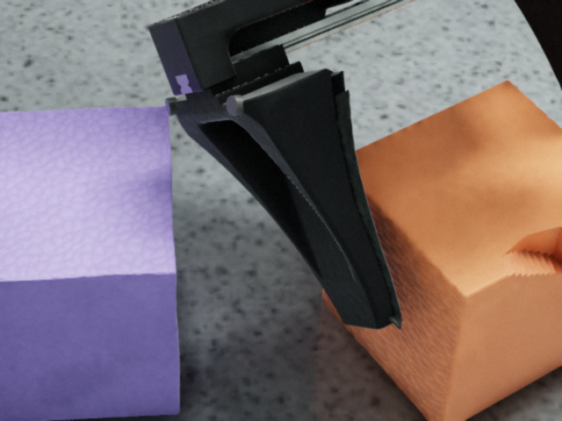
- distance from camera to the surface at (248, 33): 0.401m
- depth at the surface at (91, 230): 0.410m
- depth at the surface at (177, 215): 0.499m
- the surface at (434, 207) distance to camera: 0.423m
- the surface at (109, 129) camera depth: 0.436m
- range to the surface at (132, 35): 0.556m
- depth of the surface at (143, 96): 0.535m
